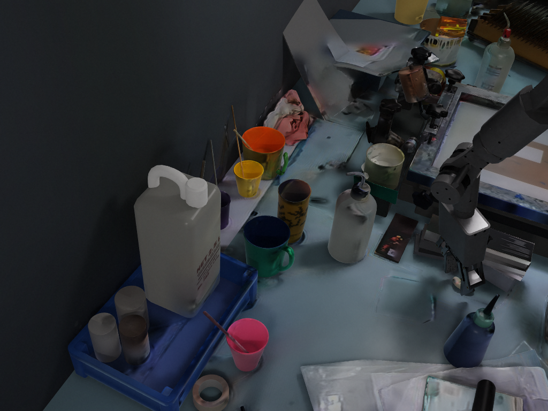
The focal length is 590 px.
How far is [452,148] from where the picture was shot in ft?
4.366

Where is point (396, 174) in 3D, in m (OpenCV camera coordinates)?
(0.260, -0.065, 1.258)

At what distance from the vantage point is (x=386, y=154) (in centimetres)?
130.6

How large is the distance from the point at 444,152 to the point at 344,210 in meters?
0.349

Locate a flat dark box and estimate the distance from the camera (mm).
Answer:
[397,242], 1236 mm

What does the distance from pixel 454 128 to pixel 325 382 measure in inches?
27.95

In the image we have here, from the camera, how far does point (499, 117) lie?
74.5 centimetres

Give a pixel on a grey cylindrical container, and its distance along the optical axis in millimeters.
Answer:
(107, 333), 927 millimeters

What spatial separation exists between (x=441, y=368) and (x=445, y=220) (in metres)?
0.257

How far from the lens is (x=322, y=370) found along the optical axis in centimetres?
100.2

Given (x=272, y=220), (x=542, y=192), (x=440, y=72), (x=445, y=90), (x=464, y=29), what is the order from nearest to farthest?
(x=272, y=220), (x=542, y=192), (x=445, y=90), (x=440, y=72), (x=464, y=29)

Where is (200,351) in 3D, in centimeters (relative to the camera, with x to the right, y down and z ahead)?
(-11.6, 23.2, 93.9)

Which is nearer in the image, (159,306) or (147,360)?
(147,360)

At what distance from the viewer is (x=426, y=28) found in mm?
1831

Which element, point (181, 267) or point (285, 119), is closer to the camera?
point (181, 267)

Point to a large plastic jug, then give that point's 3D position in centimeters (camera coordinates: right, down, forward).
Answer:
[184, 263], at (-14.2, 9.2, 94.3)

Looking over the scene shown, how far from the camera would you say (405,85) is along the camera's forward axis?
52.08 inches

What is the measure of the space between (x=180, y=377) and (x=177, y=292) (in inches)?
5.42

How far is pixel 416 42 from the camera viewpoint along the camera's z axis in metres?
1.655

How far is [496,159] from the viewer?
0.788 m
